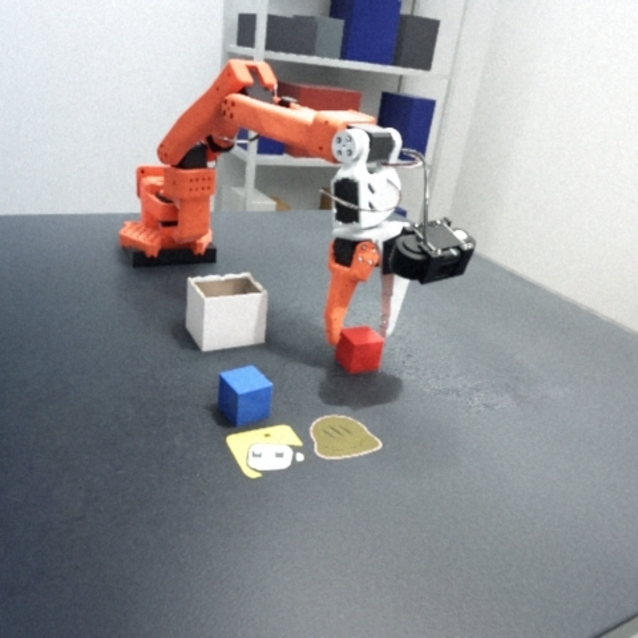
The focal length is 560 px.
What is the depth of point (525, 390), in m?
0.502
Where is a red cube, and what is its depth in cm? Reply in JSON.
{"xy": [362, 355], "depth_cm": 48.7}
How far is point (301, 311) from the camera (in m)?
0.594
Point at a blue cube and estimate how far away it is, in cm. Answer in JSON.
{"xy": [245, 399], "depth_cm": 39.7}
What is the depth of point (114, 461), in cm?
35.7
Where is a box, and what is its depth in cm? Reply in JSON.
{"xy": [226, 318], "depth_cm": 49.2}
